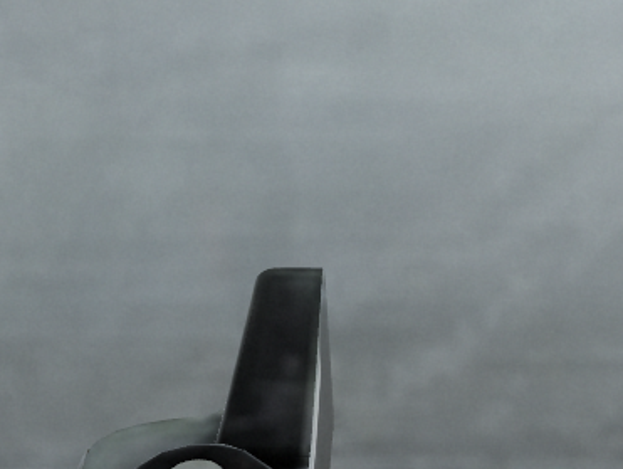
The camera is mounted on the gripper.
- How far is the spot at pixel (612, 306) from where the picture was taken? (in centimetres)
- The depth is 37.3 centimetres.
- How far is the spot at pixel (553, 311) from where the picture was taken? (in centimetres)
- The depth is 37.4 centimetres.
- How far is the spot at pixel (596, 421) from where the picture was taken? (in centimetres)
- The depth is 37.4 centimetres.
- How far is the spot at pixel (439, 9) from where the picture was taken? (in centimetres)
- The depth is 37.6 centimetres.
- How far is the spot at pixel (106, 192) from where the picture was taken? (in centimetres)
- The depth is 38.3 centimetres.
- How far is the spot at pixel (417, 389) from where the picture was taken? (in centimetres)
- The depth is 37.7 centimetres.
